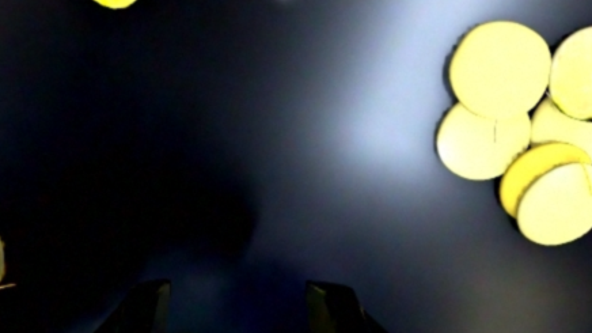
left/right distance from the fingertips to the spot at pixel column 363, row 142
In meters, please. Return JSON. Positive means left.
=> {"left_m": -0.047}
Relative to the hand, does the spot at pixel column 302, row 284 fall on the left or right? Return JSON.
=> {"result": "right"}
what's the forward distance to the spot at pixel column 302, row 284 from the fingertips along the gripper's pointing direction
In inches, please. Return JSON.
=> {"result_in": 1.5}
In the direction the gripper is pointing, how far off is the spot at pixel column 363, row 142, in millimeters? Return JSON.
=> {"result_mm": 38}
